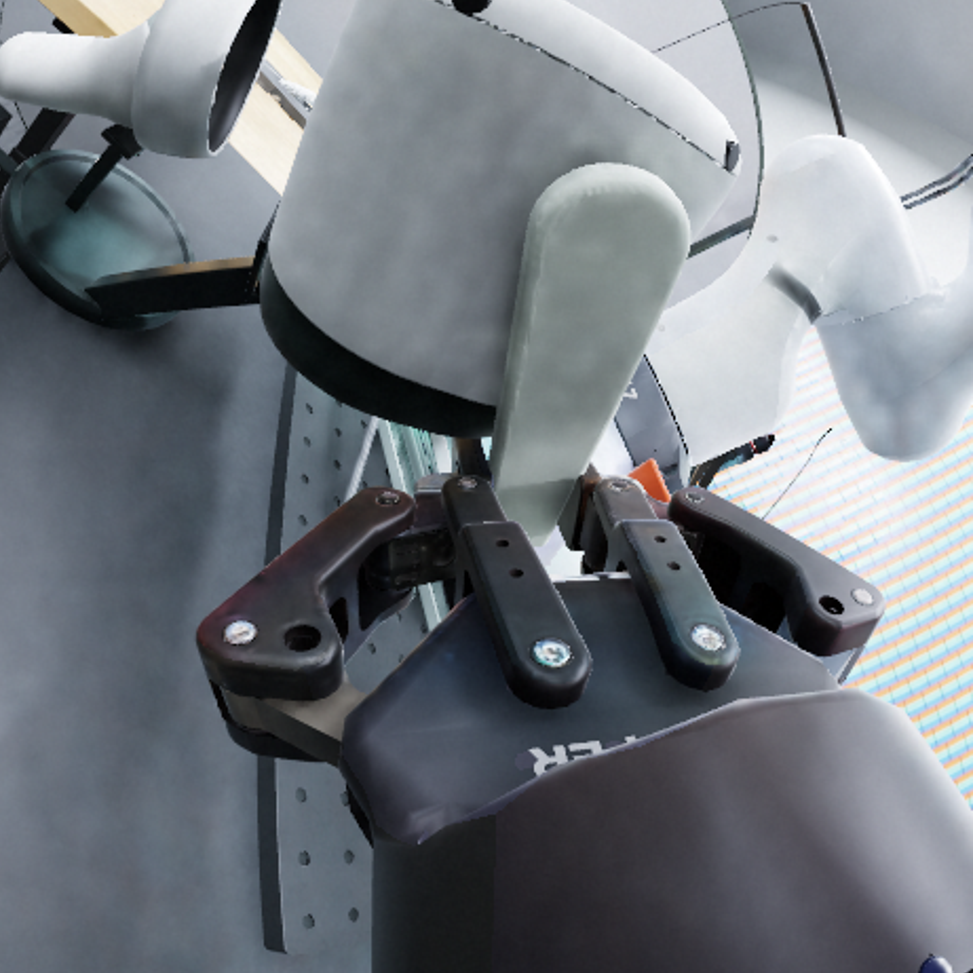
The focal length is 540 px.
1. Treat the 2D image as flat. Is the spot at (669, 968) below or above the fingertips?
below
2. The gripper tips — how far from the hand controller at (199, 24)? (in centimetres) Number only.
18.4
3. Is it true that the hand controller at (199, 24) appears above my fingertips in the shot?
yes
